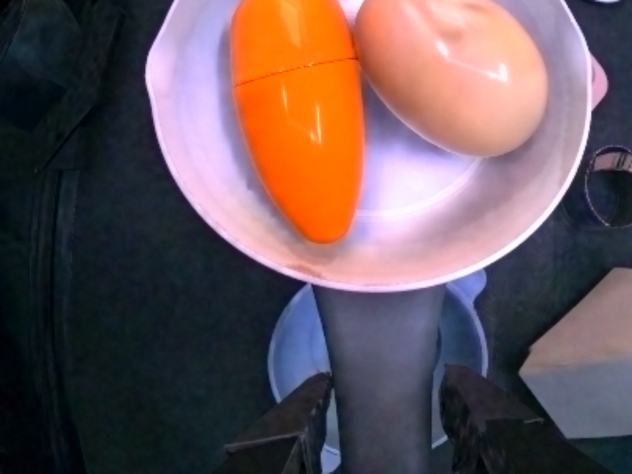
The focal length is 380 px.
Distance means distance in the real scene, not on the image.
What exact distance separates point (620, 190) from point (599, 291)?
0.264ft

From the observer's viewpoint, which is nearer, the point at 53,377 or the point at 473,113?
the point at 473,113

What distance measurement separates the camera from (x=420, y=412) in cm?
8.1

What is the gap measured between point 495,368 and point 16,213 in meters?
0.439

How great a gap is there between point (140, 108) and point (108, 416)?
26.2cm

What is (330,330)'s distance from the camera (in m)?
0.089

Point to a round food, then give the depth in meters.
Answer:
(484, 104), 0.074 meters

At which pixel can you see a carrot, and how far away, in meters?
(276, 58), 0.082 meters

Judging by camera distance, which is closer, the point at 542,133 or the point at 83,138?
the point at 542,133

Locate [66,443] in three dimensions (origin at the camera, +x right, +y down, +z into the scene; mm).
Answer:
(-250, 205, 289)

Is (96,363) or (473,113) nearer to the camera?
(473,113)

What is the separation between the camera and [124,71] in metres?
0.285

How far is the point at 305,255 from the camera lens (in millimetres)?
100

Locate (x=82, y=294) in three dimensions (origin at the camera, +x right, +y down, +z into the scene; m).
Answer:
(-0.200, 0.053, 0.286)

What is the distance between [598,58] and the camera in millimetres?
225

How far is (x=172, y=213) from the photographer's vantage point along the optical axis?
0.273 metres

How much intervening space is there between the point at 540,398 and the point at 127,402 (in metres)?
0.312

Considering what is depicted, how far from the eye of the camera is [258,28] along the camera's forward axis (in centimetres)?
8.4

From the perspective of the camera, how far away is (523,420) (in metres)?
0.059
